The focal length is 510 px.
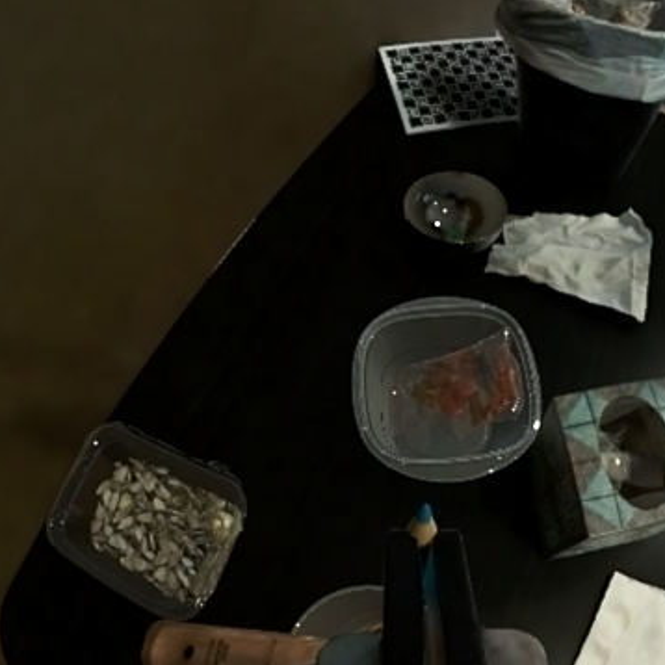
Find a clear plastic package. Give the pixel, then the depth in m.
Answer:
[478,381], 0.430 m

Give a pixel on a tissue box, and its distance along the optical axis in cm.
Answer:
(571, 426), 33.8 cm

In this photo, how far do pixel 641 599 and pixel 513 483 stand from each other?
0.17 metres

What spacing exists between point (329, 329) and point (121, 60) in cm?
35.7

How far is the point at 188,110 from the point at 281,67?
0.17m

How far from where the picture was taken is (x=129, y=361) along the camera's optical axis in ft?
1.84

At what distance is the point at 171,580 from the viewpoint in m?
0.41

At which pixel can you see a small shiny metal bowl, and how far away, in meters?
(446, 210), 0.628 meters

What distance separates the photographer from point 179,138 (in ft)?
1.64

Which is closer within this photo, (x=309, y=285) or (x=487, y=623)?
(x=487, y=623)

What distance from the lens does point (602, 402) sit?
13.50 inches

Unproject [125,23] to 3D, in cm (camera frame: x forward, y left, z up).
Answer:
(37.0, 19.0, 27.2)

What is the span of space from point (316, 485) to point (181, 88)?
42.3 cm

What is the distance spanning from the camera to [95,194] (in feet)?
1.42

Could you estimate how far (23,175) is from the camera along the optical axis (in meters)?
0.35

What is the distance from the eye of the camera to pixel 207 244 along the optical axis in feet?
2.02

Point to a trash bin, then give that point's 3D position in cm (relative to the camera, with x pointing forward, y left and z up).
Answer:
(576, 125), at (54.7, -30.0, 26.2)

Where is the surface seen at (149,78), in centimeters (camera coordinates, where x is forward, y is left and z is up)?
(42.7, 18.0, 24.1)

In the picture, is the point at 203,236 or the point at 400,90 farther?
the point at 400,90

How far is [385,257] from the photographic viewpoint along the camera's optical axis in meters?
0.62

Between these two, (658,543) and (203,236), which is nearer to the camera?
(658,543)
